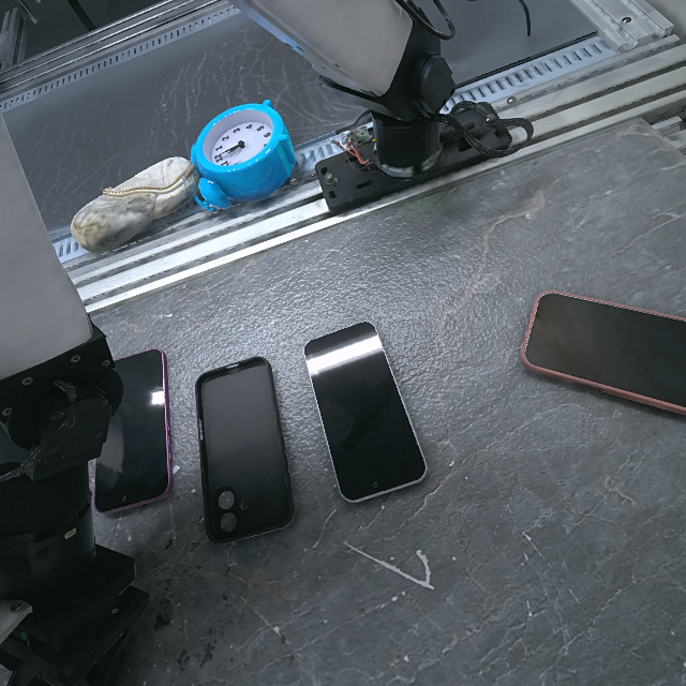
Question: Is it the case that point (x=48, y=219) lies farther from the camera than the pink phone case at pixel (x=612, y=391)?
Answer: Yes.

Question: Say the depth of the black phone case at pixel (x=264, y=475). [millimeters] Digits only.
Answer: 335

Question: Which is the more faraway one, the blue alarm clock at pixel (x=259, y=159) or point (x=337, y=639)?
Answer: blue alarm clock at pixel (x=259, y=159)

Question: the depth at point (x=401, y=607)? [millimeters] Digits only.
Answer: 281

Question: checking depth order, point (x=273, y=302) or point (x=29, y=602) nearer the camera?
Answer: point (x=29, y=602)

